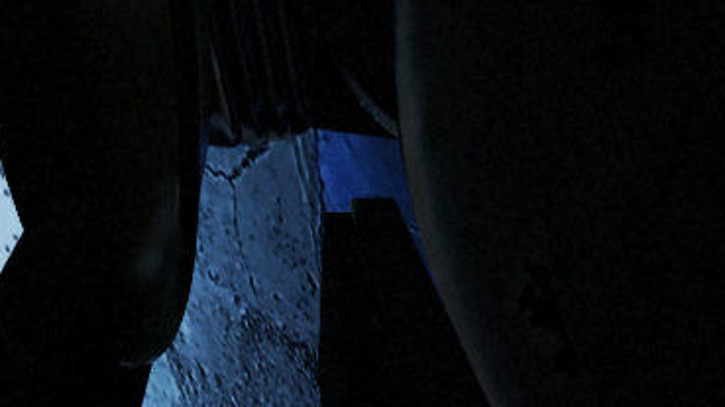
For alignment with pixel <468, 14>, the direction of travel is right.
Aiming the end effector at pixel <468, 14> requires, in the camera image, a move up.
The straight-line distance between the gripper tips and pixel <55, 38> is 14.5 centimeters.
In the gripper's forward direction, the gap from the tips to pixel <468, 14> measures 6.5 centimeters.
